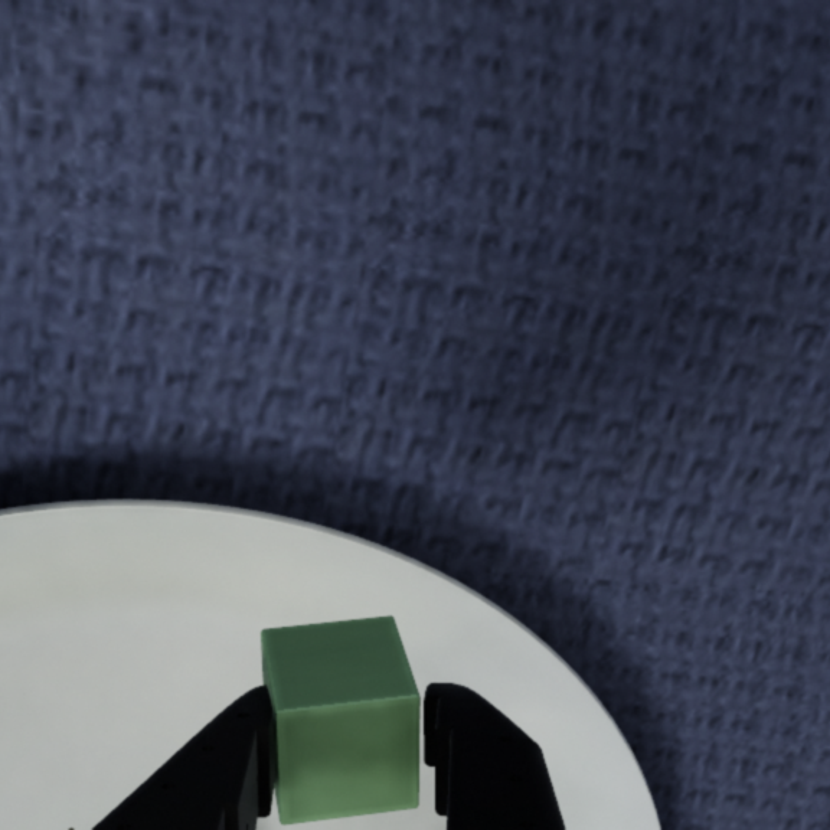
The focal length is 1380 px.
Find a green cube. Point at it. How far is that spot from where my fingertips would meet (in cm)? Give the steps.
Where the fingertips would meet: at (378, 704), depth ≈ 20.4 cm
Green cube: at (336, 742), depth ≈ 18.9 cm
Forward = object depth - fingertip depth = 18.9 - 20.4 = -1.5 cm
Right of the fingertips ≈ -0.6 cm
Down from the fingertips ≈ 0.2 cm
Total distance = sqrt(forward^2 + right^2 + down^2) = sqrt((-1.5)^2 + (-0.6)^2 + 0.2^2) = 1.6 cm
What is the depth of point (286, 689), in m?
0.189
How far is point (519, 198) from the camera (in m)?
0.256
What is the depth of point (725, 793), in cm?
32.7
